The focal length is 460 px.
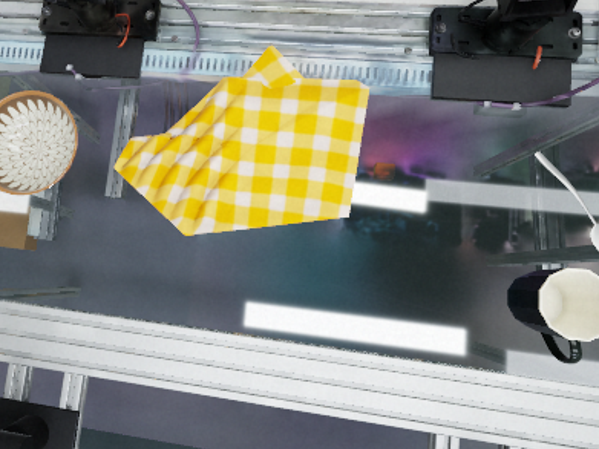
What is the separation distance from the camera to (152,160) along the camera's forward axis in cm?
63.6

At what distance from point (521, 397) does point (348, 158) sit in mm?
385

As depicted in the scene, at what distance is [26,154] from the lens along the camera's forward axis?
64.9cm

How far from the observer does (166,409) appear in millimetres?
1347

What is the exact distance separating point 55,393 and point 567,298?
52.44 inches

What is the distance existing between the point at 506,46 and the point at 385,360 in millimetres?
469

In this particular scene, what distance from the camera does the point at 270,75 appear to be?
26.75 inches

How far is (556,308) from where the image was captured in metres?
0.70

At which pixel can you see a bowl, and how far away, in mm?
[14, 161], 641 mm

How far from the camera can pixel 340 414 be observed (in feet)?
2.19

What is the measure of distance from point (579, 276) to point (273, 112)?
0.43 metres

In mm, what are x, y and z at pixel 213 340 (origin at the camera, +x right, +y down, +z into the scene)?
(-134, 169, 669)

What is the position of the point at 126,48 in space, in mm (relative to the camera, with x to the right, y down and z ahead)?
(-283, -286, 690)

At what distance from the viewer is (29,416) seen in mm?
605

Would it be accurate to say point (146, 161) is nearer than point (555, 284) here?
Yes

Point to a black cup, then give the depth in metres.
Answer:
(553, 308), 0.699 metres

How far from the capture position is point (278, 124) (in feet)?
2.16
